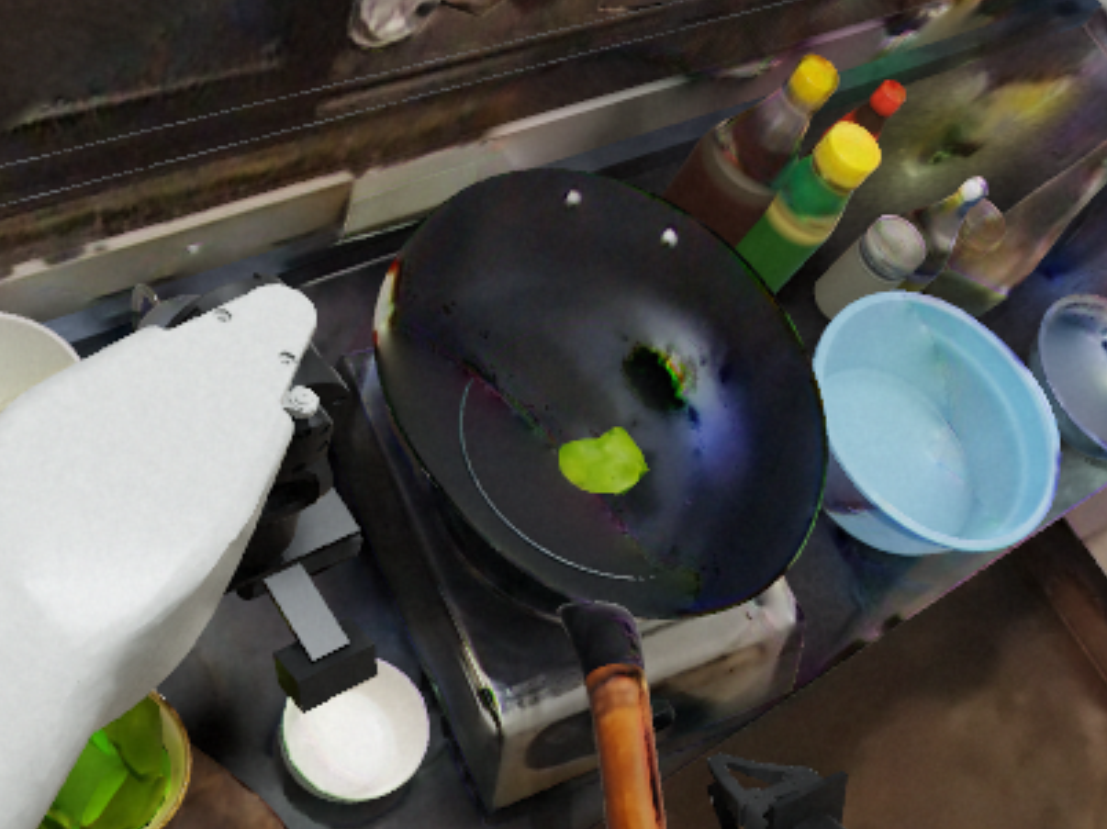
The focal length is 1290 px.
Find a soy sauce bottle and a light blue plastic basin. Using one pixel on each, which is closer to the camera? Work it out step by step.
Soy sauce bottle: pixel (720, 180), depth ≈ 118.3 cm
Light blue plastic basin: pixel (932, 442), depth ≈ 135.8 cm
Compare the depths: 118.3 < 135.8
Closer: soy sauce bottle
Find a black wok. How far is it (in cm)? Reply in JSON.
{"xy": [472, 296], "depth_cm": 98.9}
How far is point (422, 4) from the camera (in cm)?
115.9
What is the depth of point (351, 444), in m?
1.035
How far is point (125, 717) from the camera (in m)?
0.812
